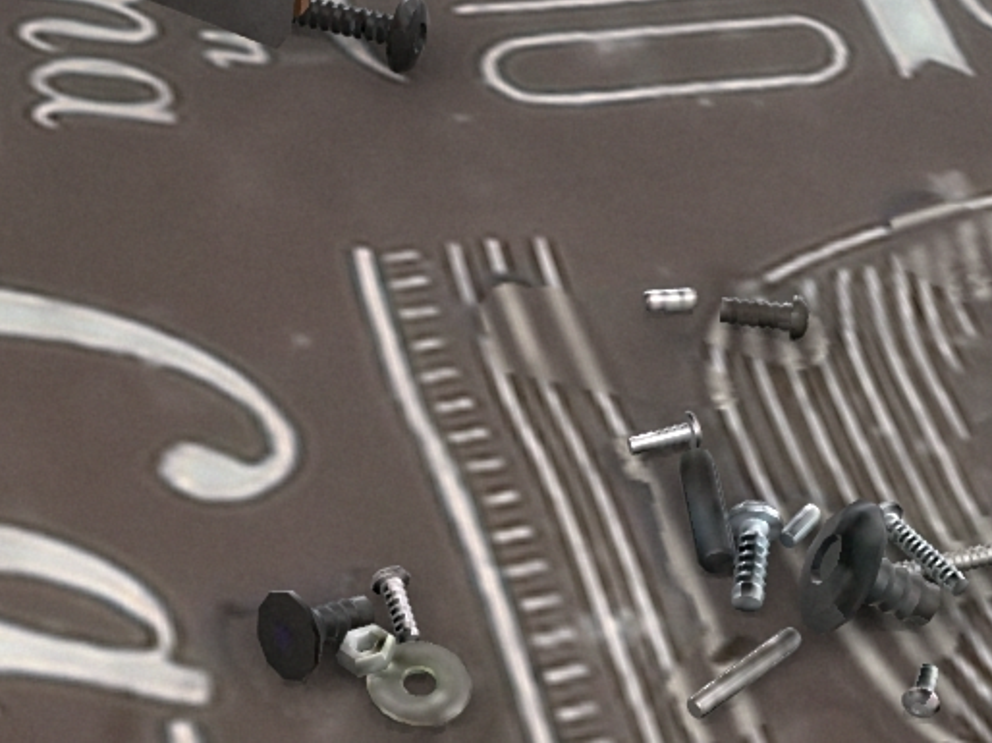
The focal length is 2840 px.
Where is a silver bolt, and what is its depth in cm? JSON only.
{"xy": [751, 520], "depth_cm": 28.3}
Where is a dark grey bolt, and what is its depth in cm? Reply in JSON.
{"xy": [838, 549], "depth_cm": 27.7}
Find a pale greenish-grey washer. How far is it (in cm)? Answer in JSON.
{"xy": [440, 707], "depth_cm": 26.4}
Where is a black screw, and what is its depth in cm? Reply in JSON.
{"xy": [408, 51], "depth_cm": 33.2}
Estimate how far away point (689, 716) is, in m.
0.269
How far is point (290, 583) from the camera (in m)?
0.276
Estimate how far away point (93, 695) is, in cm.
26.3
